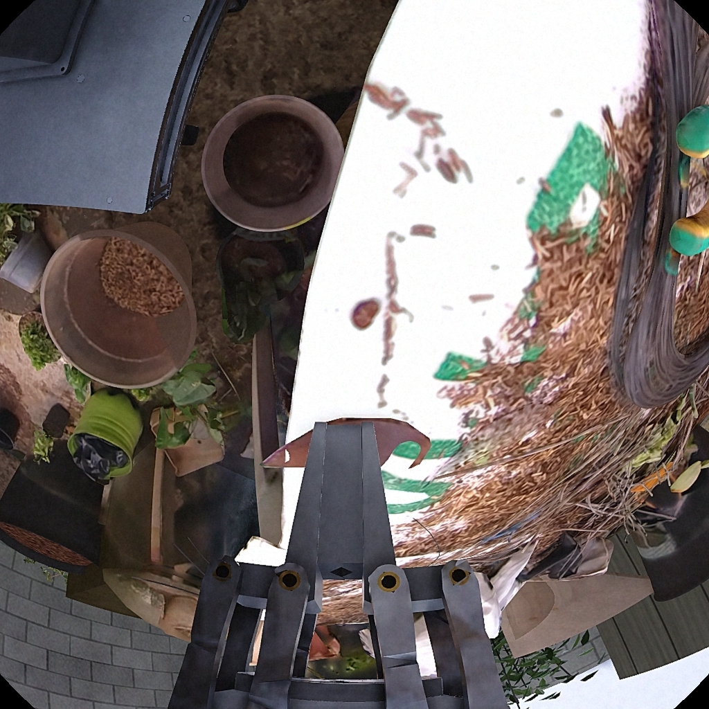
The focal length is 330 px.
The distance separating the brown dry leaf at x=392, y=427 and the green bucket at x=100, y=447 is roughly 43.8in.
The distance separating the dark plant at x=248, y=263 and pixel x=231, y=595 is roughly 27.5in.
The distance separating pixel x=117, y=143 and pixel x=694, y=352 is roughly 25.6in.
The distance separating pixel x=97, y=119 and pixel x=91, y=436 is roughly 36.2in.
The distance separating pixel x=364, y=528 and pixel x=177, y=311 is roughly 34.5in.
